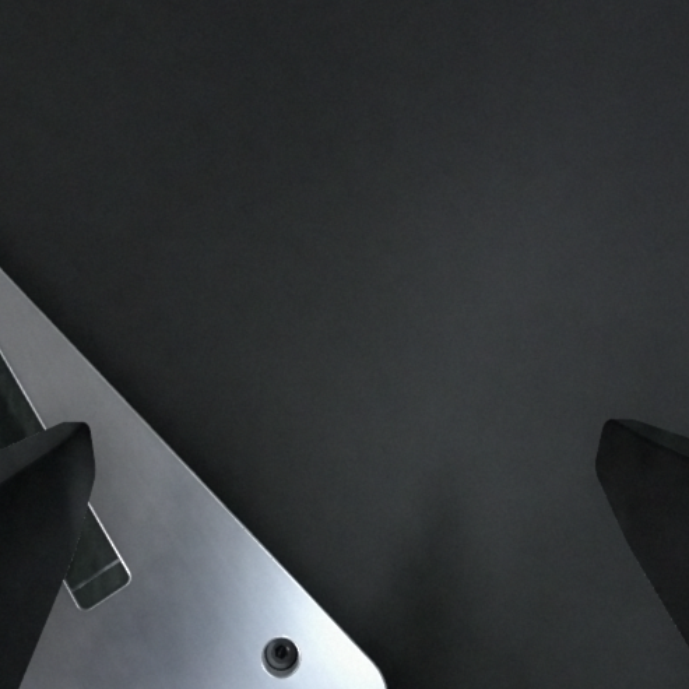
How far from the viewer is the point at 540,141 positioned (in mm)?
201

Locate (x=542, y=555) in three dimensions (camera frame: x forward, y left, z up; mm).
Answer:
(160, -49, -52)

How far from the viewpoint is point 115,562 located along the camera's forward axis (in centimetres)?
13.2

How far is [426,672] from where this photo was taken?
14.9 cm

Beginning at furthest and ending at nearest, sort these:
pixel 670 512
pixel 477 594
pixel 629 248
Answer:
pixel 629 248 > pixel 477 594 > pixel 670 512

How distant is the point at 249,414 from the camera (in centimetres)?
16.5

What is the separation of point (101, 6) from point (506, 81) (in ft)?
0.415

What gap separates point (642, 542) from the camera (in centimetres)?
10.0

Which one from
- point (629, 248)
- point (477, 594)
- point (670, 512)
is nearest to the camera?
point (670, 512)

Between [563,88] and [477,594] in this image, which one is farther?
[563,88]

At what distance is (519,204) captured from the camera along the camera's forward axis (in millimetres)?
193

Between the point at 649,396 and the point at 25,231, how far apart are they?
6.85 inches

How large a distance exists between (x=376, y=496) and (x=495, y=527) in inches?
1.19

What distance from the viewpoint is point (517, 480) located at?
6.53 inches

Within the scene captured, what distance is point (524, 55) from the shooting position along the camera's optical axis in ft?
0.691

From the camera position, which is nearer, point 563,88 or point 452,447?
point 452,447

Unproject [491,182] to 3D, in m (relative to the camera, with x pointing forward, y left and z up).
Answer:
(0.195, -0.042, 0.046)

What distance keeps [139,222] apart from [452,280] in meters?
0.088

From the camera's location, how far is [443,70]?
20.6cm

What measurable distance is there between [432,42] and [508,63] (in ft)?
0.078

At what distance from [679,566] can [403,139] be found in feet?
0.465

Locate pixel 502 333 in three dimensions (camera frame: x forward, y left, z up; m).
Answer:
(0.179, -0.042, 0.003)

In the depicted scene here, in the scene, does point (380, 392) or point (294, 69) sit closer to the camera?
point (380, 392)
